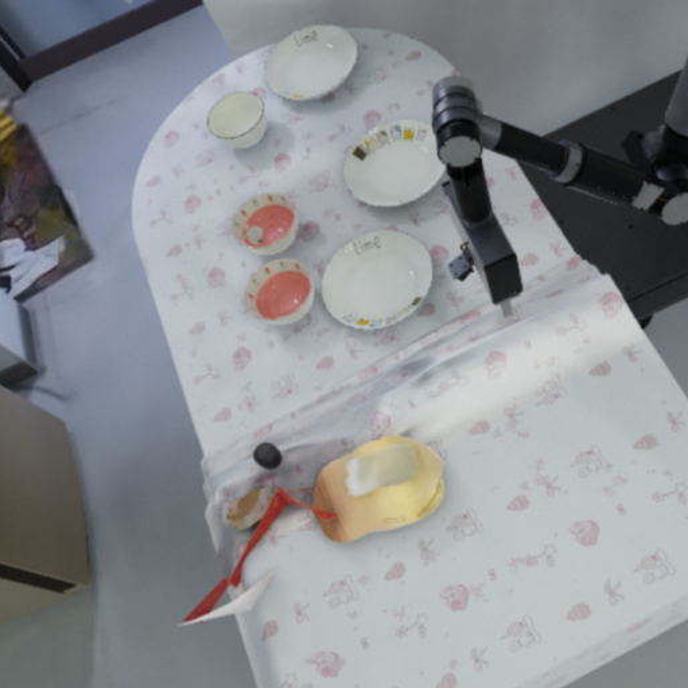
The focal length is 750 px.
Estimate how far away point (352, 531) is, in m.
1.075
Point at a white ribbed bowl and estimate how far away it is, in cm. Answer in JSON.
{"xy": [244, 108], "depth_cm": 154.2}
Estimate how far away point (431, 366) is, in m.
1.174
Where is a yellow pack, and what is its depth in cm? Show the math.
Pixel: (365, 517)
Edge pixels: (363, 445), (391, 528)
Span in pixels = sqrt((391 - 363)^2 + (528 - 445)^2) = 88 px
Physical span: about 12.8 cm
Depth = focal length * physical span / span in pixels = 750 * 12.8 / 88 = 109.1 cm
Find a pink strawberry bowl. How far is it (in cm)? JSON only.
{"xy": [283, 280], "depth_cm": 136.8}
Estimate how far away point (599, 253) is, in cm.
169.4
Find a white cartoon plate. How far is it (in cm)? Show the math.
Pixel: (376, 291)
Edge pixels: (329, 312), (425, 247)
Span in pixels = sqrt((425 - 329)^2 + (312 - 247)^2) = 116 px
Physical span: about 20.3 cm
Depth = focal length * physical span / span in pixels = 750 * 20.3 / 116 = 131.2 cm
